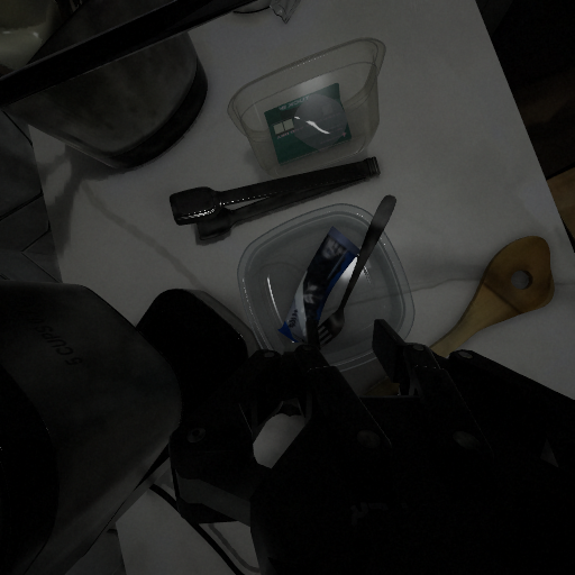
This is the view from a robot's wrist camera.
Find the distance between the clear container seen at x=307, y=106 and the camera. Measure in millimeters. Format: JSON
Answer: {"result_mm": 227}
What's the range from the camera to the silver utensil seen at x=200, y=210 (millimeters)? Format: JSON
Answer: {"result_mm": 272}
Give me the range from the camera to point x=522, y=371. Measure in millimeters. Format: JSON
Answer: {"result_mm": 275}
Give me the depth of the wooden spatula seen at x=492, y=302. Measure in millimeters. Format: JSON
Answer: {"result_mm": 275}
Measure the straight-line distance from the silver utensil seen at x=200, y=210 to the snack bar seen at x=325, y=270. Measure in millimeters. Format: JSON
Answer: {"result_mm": 152}
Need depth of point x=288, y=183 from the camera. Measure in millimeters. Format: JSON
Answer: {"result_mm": 287}
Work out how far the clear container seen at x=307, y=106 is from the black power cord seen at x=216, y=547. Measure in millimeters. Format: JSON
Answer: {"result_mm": 489}
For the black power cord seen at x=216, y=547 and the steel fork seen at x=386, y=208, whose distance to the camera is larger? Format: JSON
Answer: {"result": "black power cord"}
